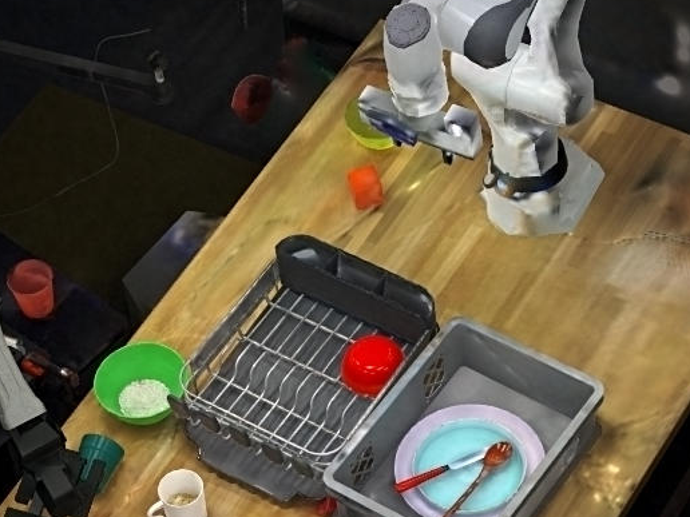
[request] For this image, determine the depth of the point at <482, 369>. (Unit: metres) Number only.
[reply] 4.48
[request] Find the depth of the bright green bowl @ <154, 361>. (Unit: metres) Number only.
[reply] 4.53
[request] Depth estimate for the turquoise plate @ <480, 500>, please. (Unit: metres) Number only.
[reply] 4.33
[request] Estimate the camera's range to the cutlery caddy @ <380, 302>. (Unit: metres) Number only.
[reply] 4.44
